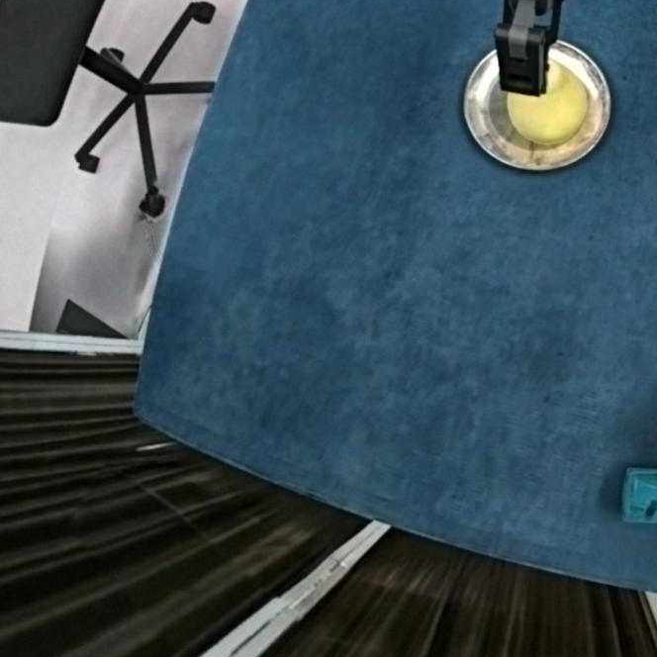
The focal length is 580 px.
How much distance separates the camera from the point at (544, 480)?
About 0.476 m from the camera.
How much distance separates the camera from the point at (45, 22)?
About 1.025 m from the camera.
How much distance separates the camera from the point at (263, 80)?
About 0.593 m from the camera.
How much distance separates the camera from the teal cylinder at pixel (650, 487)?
About 0.403 m from the camera.
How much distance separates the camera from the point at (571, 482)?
About 0.468 m from the camera.
